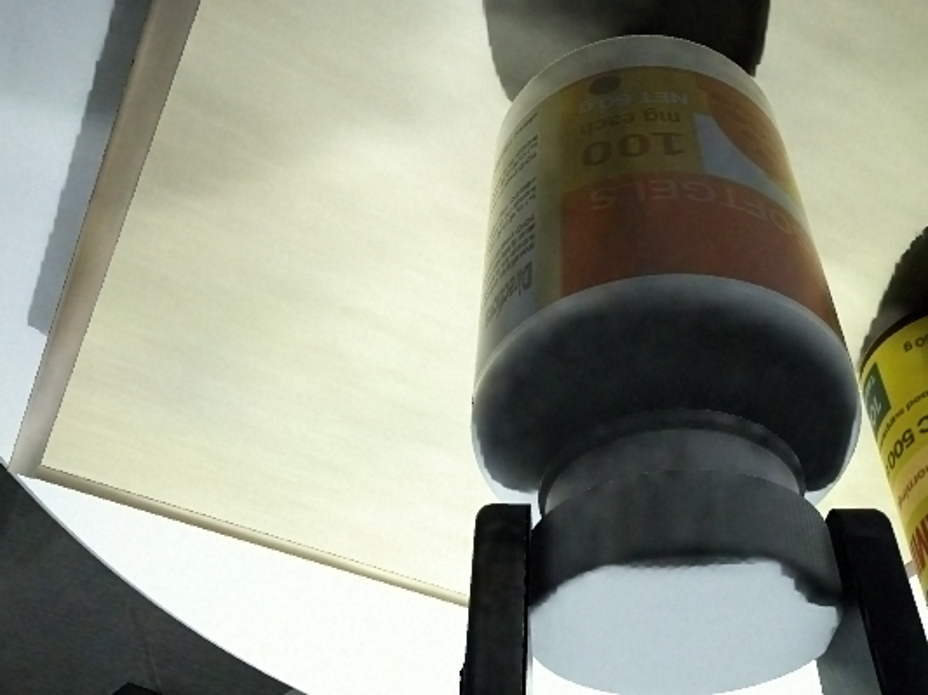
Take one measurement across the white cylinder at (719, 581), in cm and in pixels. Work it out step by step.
Actual size ≈ 3.6 cm
Edges: (531, 581), (840, 581)
Apparent size = 840 − 531 = 309 px
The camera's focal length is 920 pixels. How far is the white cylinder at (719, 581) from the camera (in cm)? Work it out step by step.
Distance from the camera = focal length × actual size / apparent size = 920 × 3.6 / 309 = 10.7 cm
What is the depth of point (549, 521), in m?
0.113
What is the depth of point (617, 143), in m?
0.142
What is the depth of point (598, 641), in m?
0.116
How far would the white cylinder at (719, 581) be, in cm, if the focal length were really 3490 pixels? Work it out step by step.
Distance from the camera = focal length × actual size / apparent size = 3490 × 3.6 / 309 = 40.7 cm
